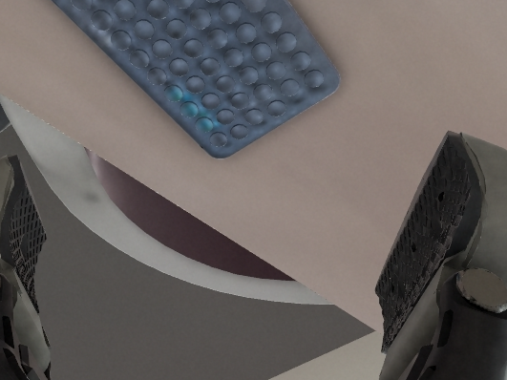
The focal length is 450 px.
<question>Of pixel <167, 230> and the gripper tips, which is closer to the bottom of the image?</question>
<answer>Pixel <167, 230></answer>
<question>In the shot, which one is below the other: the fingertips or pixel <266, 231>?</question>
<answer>Pixel <266, 231></answer>
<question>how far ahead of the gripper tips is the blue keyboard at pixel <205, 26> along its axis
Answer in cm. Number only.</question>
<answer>17.7</answer>
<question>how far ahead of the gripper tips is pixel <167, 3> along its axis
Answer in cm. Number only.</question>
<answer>17.9</answer>
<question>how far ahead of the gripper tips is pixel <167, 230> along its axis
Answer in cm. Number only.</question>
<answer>24.0</answer>
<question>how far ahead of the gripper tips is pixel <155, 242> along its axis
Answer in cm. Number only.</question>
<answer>22.2</answer>
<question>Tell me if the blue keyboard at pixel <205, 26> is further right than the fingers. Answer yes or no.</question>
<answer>No</answer>
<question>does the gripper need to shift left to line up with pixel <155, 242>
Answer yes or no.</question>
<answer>Yes</answer>
